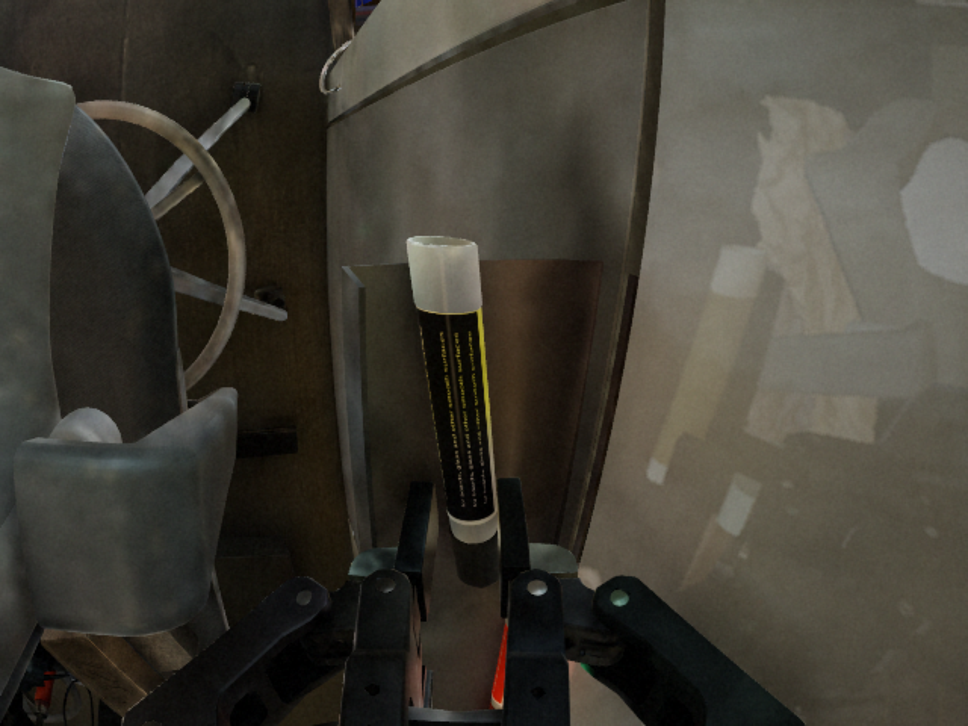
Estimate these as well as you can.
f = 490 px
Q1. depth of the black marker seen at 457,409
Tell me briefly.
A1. 4.9 inches from the camera.

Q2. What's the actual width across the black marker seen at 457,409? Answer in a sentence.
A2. I'd estimate 0.7 inches.

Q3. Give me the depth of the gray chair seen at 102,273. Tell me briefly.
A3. 7.7 inches, roughly.

